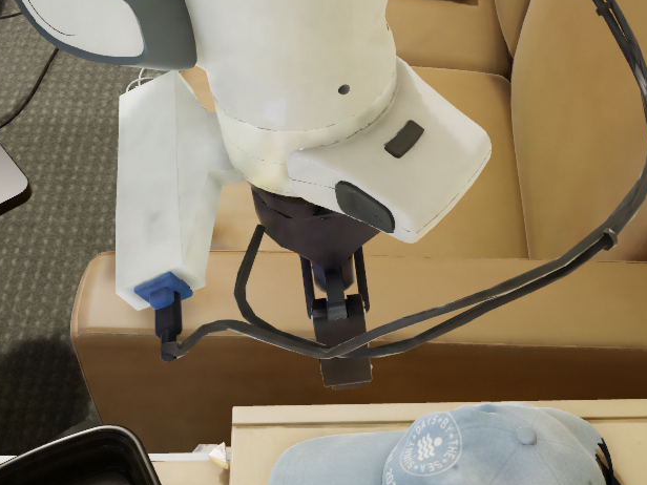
Does the camera see point [118, 325] from a shorter distance than point [567, 17]? Reply YES or NO. Answer: YES
Next: point [44, 253] or point [461, 163], which is closer to the camera? Tell me briefly. Answer: Closer: point [461, 163]
If I'm looking through this camera, how far away is point [143, 141]? [centimetres] Roughly is fine. Tell me briefly. Answer: 52 centimeters from the camera.
How far from the camera would you say point [477, 64] is? [centimetres] Roughly is fine. Tell me briefly. Answer: Approximately 161 centimeters.
i need the depth for point [94, 279]
[centimetres] Roughly is fine. Tell me briefly. Answer: Maybe 101 centimeters.
Calculate the distance from point [567, 17] to point [118, 325]. [centimetres] Roughly is fine. Answer in a sentence. Answer: It's about 67 centimeters.
how far away is point [477, 64] from point [143, 141]
[centimetres] Roughly is fine. Tell me briefly. Answer: About 116 centimeters.
